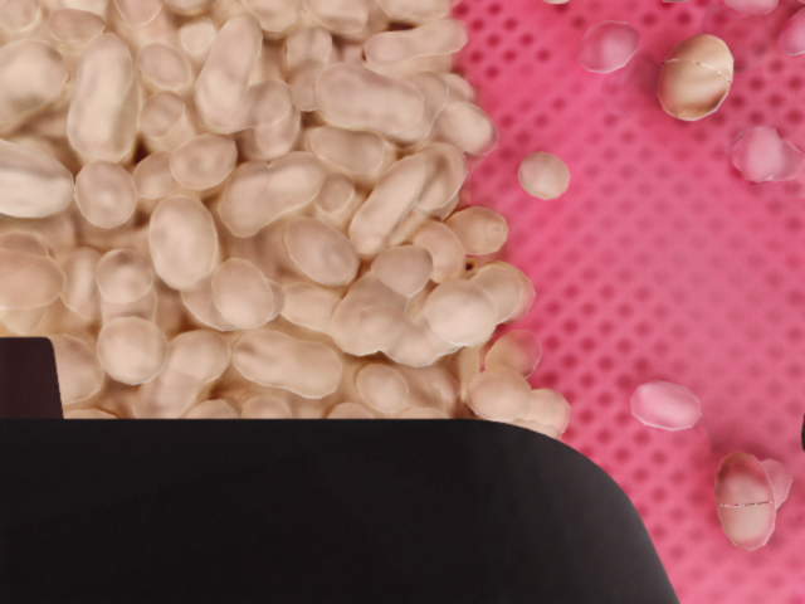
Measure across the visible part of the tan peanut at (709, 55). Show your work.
Real size ≈ 1.3 cm
Edges: (675, 46), (733, 62)
Apparent size = √((733 − 675)² + (62 − 46)²) = 60 px
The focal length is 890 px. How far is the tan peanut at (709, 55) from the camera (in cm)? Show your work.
Distance = focal length × real size / apparent size = 890 × 1.3 / 60 = 19.3 cm
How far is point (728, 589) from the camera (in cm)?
19.8
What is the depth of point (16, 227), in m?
0.19
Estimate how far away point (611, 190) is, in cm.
21.4
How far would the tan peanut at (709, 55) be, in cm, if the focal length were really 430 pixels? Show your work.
Distance = focal length × real size / apparent size = 430 × 1.3 / 60 = 9.3 cm
